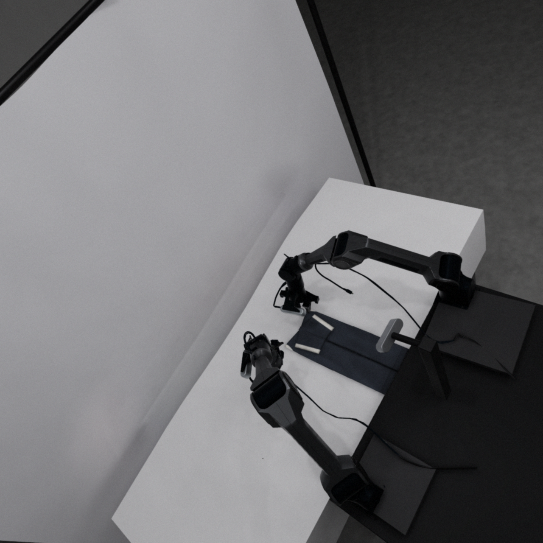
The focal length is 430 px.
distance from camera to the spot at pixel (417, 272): 1.196 m
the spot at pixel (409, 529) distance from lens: 1.044 m
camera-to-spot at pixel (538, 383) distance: 1.101 m
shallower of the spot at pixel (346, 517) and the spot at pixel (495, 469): the spot at pixel (495, 469)
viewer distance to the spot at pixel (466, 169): 2.582 m
